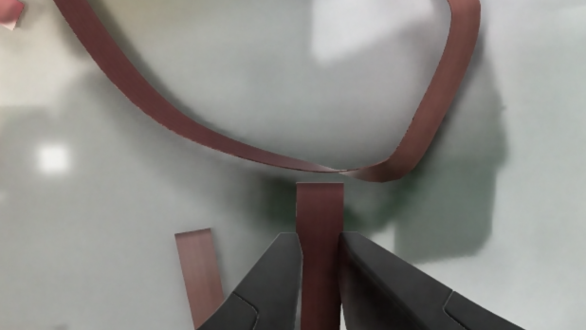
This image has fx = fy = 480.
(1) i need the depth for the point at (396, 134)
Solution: 18.0 cm
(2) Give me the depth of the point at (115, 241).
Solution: 14.9 cm
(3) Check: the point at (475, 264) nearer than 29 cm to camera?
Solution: Yes
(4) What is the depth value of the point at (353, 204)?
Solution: 17.8 cm
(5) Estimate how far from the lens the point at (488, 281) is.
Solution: 20.6 cm
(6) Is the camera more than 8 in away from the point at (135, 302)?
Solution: No
